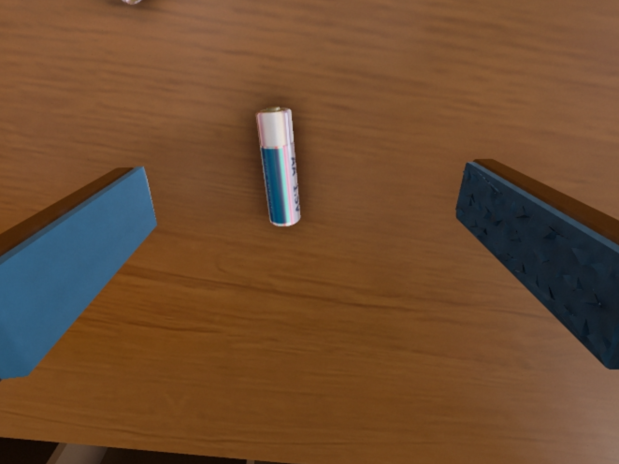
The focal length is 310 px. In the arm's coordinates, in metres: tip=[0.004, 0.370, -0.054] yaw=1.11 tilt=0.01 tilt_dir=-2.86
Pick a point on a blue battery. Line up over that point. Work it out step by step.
Blue battery: at (270, 134)
Spot straight below the gripper: (301, 153)
Error right in the image ≈ -0.012 m
Error up in the image ≈ 0.012 m
Image right, in the arm's axes = (cos(yaw), sin(yaw)) = (cos(1.11), sin(1.11)) = (0.445, 0.896)
Image up, in the arm's axes = (-sin(yaw), cos(yaw)) = (-0.896, 0.445)
Move = error right × image right + error up × image up = -0.012 × (0.445, 0.896) + 0.012 × (-0.896, 0.445) = (-0.016, -0.005) m
Goal = tip + move = (0.004, 0.370) + (-0.016, -0.005) = (-0.012, 0.365) m
Distance to move = √((-0.016)² + (-0.005)²) = 0.017 m
Lined up before moving (within 0.02 m)? 0.017 < 0.02, so yes
